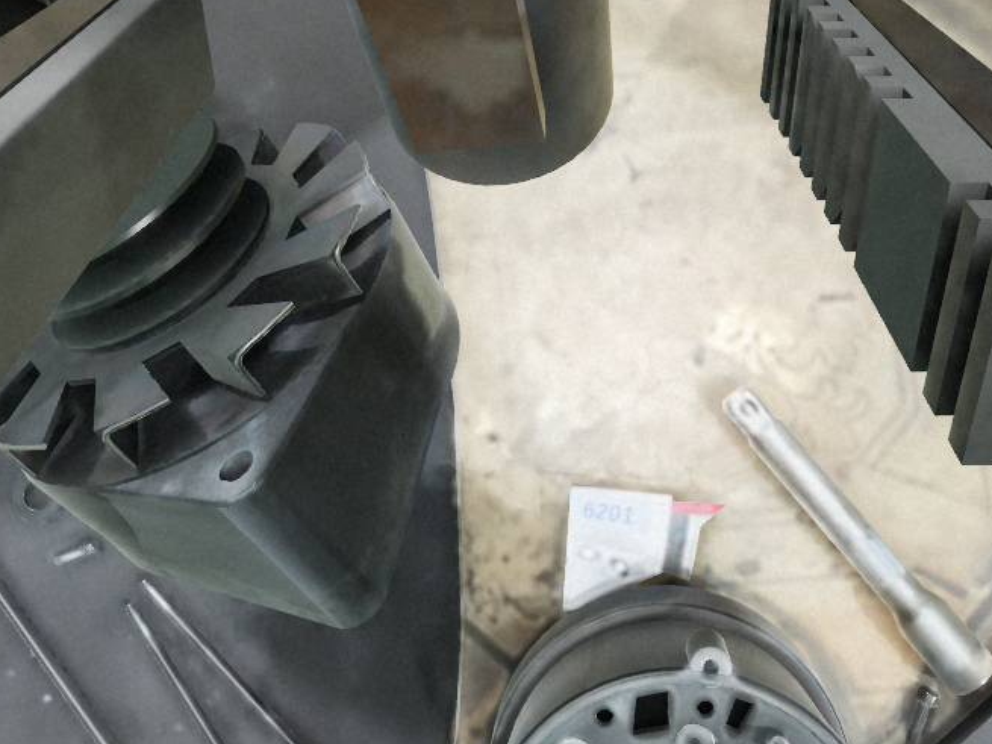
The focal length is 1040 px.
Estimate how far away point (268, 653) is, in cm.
39.9
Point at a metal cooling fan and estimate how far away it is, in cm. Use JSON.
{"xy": [336, 194], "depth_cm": 30.9}
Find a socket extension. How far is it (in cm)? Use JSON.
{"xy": [839, 520], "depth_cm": 38.2}
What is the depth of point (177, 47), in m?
0.087
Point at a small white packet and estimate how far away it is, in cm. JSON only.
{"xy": [664, 538], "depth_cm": 39.0}
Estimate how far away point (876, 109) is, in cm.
6.6
